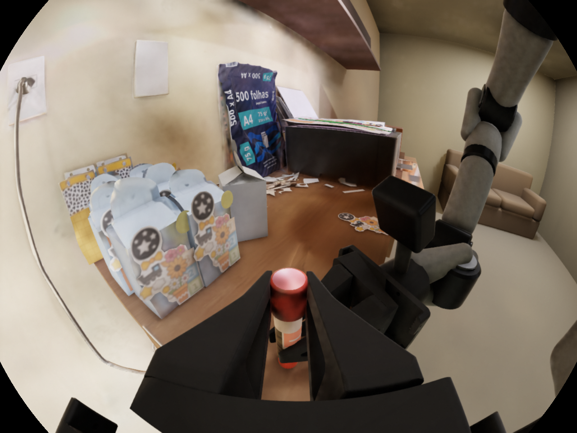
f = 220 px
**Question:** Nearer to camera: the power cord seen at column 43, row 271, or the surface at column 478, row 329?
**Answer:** power cord seen at column 43, row 271

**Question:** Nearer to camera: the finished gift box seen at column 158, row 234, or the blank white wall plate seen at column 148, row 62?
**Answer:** finished gift box

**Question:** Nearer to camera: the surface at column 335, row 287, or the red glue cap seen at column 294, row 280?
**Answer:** red glue cap seen at column 294, row 280

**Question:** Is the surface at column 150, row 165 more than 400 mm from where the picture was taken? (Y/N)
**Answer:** N.

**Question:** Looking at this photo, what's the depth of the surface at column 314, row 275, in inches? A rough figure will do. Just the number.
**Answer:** 4

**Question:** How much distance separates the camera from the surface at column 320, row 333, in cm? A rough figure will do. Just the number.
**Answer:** 6

